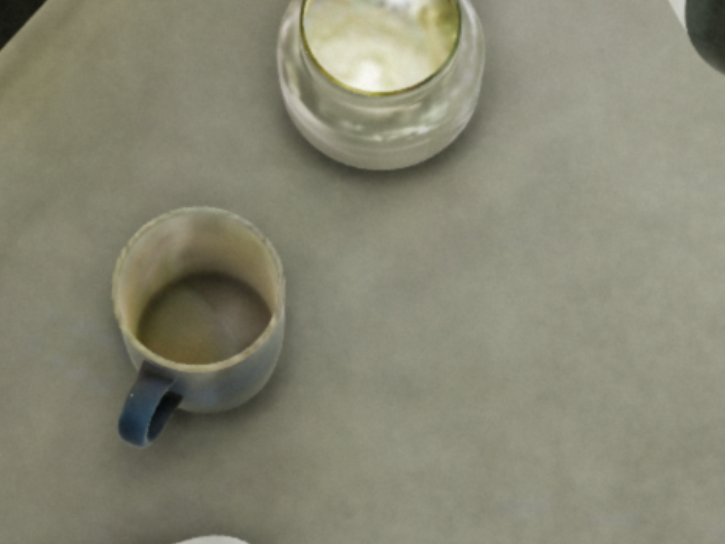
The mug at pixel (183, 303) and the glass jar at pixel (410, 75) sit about 12.0 centimeters from each other.
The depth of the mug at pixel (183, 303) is 118.8 centimeters.
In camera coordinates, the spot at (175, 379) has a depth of 112.7 centimeters.
